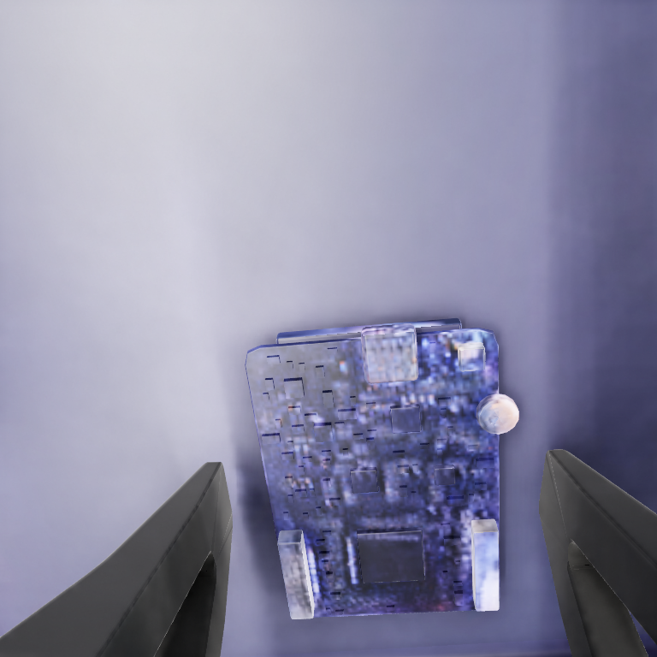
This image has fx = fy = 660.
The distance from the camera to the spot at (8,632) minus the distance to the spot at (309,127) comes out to -3.1 cm.
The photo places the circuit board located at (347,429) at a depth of 11.2 cm.
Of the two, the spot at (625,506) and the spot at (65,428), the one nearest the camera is the spot at (625,506).
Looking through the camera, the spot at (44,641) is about 6.3 cm away.
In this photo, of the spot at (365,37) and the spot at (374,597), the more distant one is the spot at (374,597).
